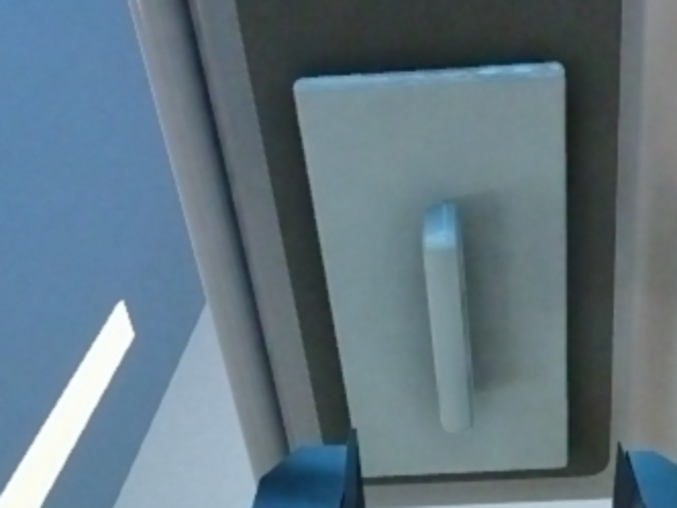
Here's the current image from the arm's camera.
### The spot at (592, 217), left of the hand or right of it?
right

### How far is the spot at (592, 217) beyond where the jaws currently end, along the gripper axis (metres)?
0.055

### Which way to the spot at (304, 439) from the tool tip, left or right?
left

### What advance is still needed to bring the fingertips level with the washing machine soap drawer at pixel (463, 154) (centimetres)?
5.2

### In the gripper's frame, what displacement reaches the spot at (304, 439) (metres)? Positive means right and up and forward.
[-0.043, -0.051, 0.056]

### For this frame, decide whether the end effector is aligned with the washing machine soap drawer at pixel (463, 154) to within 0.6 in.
No.

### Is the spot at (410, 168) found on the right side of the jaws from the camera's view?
No.

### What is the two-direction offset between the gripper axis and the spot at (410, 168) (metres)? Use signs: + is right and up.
[-0.015, 0.028]

